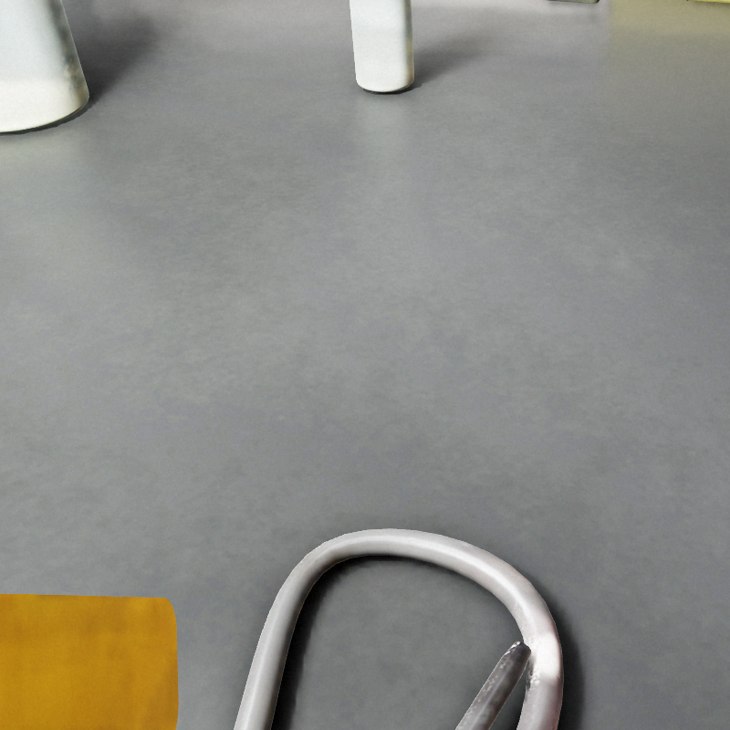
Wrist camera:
1. How big is the sideways gap from the hand to the white container at (394, 69), and which way in inches? Reply in plain English.
Roughly 1.1 in to the left for the white container at (394, 69).
2. Which way is pixel (580, 210), left or right of the gripper jaws? Answer in a sentence.
Pretty sure it's right.
3. Tell me which way, left or right, the TCP should go for pixel (373, 404). Tell me briefly.
Left.
4. Find the gripper-frame vertical offset from the pointing axis to the white container at (394, 69). [inches] Answer in a sentence.
Nudge it 4.5 in up.
5. How far is it, along the gripper's heading, from the fingertips to the white container at (394, 69) in inches? Tell me briefly.
9.3 in in the pointing direction.
